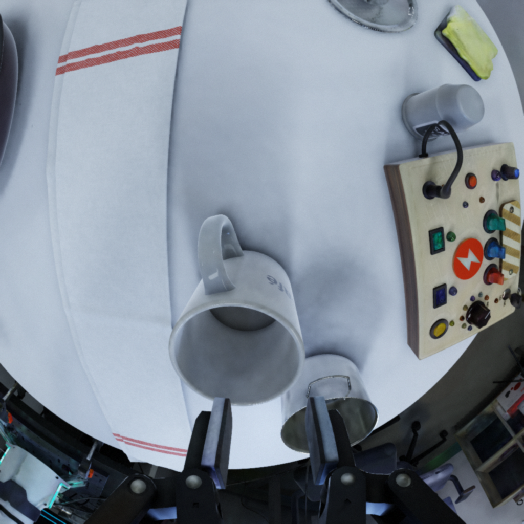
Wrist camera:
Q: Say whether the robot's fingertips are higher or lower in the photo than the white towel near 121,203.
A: Lower.
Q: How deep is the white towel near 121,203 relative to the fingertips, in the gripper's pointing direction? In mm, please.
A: 133 mm.
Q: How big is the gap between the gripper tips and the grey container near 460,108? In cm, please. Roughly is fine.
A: 21 cm.
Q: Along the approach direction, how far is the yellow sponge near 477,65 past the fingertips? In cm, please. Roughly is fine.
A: 11 cm.
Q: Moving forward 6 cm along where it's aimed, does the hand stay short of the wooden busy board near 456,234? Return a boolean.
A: True
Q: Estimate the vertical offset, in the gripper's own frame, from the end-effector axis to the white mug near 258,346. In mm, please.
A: Down 39 mm.
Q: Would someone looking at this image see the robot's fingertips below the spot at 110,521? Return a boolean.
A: False.
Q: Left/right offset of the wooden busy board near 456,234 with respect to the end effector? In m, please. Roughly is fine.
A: Right 0.17 m.
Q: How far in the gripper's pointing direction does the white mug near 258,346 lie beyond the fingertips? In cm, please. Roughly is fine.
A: 10 cm.
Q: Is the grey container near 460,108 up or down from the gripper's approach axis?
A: Up.
